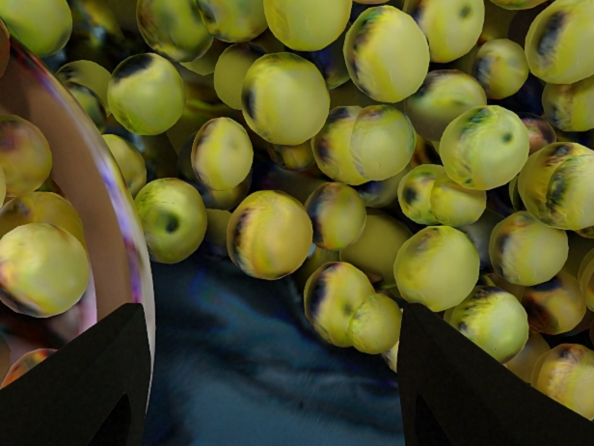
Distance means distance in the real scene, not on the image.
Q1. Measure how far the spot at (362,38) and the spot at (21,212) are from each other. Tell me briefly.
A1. Around 5.2 inches, point to point.

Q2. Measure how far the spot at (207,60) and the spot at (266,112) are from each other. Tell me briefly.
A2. Around 2.3 inches, point to point.

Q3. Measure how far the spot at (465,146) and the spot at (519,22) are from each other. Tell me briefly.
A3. Around 3.1 inches, point to point.

